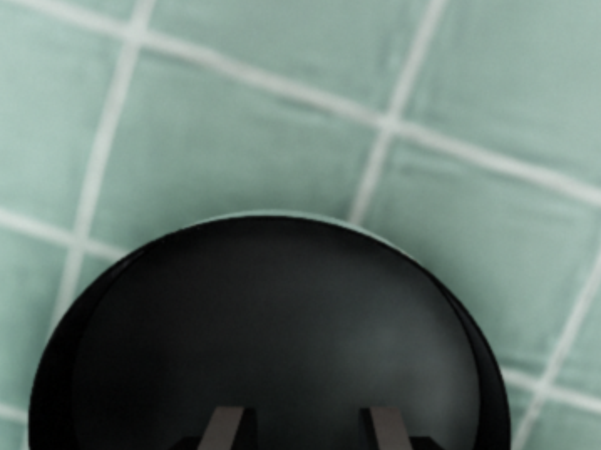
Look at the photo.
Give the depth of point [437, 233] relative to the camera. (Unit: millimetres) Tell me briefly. The camera's distance to point [437, 233] comes out to 96 millimetres.
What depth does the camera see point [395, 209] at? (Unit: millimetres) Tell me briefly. Point [395, 209] appears at a camera distance of 95 millimetres.
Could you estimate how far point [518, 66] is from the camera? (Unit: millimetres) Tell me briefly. The camera sees point [518, 66] at a depth of 90 millimetres.
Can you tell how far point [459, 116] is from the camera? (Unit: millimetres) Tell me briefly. Measured from the camera, point [459, 116] is 92 millimetres away.
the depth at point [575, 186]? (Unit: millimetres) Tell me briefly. The depth of point [575, 186] is 93 millimetres.
